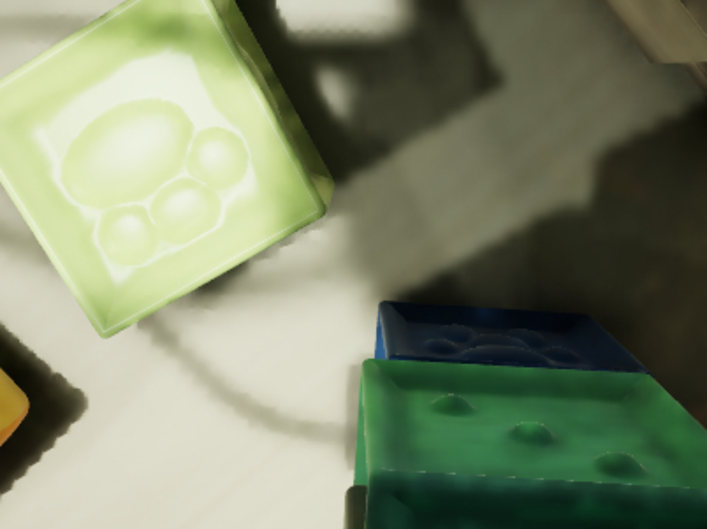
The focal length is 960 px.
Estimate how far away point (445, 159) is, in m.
0.235
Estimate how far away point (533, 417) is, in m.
0.161
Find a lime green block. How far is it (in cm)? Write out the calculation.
Position in the image: (104, 116)
Opposite edges: (79, 28), (219, 274)
Size in pixels = sqrt((219 - 79)^2 + (274 - 28)^2) = 283 px
Actual size ≈ 5.3 cm
Depth = focal length * actual size / size in pixels = 960 * 5.3 / 283 = 18.0 cm
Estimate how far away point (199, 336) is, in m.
0.249
